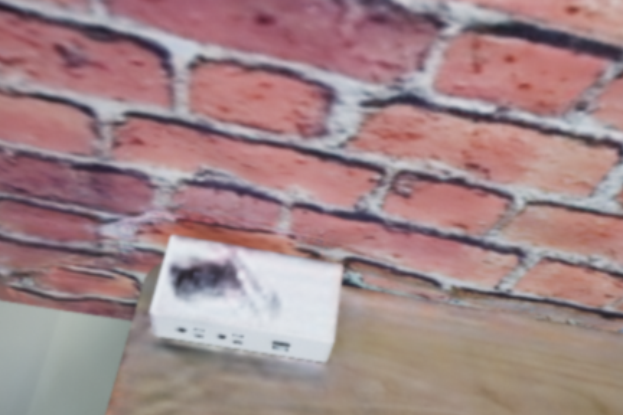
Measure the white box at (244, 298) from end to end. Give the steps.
Actual size ≈ 13.8 cm
Endpoints: (157, 284), (337, 313)
Size in pixels = √((337 − 157)² + (313 − 284)²) = 182 px
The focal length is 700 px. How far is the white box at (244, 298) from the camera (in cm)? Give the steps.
Distance = focal length × actual size ÷ size in pixels = 700 × 13.8 ÷ 182 = 53.1 cm
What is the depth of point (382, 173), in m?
0.504
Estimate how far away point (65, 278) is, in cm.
70.4
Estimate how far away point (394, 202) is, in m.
0.538
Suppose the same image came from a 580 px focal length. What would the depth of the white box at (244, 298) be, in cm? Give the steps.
Distance = focal length × actual size ÷ size in pixels = 580 × 13.8 ÷ 182 = 44.0 cm
